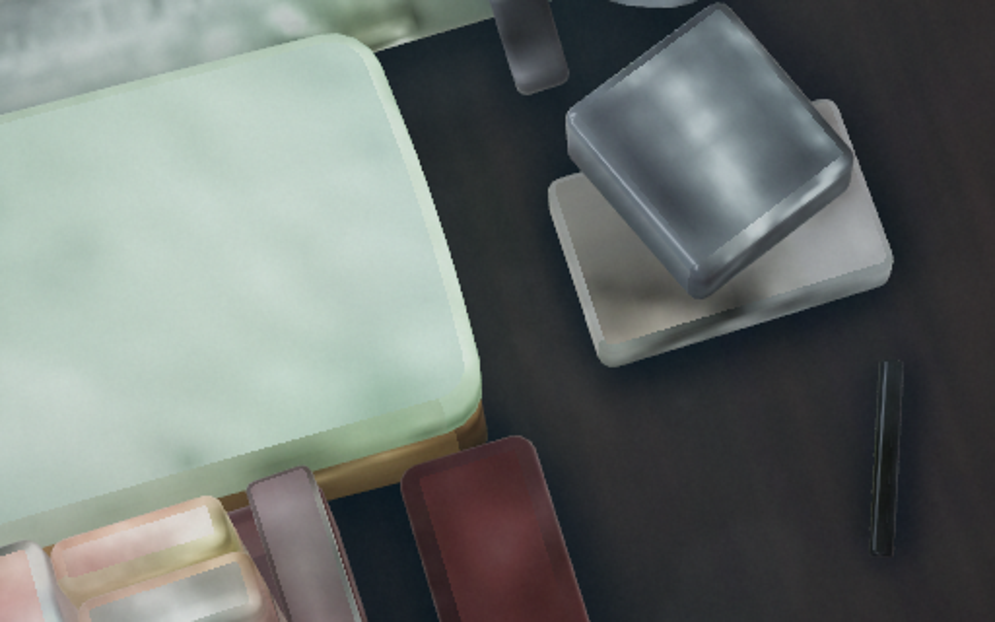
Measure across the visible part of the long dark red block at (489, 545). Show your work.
Physical span ≈ 2.8 cm
Edges: (423, 566), (559, 525)
Apparent span = √((559 − 423)² + (566 − 525)²) = 142 px
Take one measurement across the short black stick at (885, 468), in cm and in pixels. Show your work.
Physical span ≈ 4.2 cm
Edges: (881, 557), (891, 359)
Apparent span = √((891 − 881)² + (557 − 359)²) = 198 px
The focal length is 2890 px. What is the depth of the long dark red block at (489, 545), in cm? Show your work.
Distance from the camera = focal length × physical span / apparent span = 2890 × 2.8 / 142 = 57.0 cm
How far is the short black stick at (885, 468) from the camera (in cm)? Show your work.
Distance from the camera = focal length × physical span / apparent span = 2890 × 4.2 / 198 = 61.3 cm
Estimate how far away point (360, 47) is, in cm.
58.8
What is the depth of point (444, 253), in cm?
57.4
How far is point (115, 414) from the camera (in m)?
0.57
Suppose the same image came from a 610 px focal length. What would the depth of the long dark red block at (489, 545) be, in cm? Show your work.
Distance from the camera = focal length × physical span / apparent span = 610 × 2.8 / 142 = 12.0 cm
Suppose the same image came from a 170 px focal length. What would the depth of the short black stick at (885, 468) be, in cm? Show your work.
Distance from the camera = focal length × physical span / apparent span = 170 × 4.2 / 198 = 3.6 cm
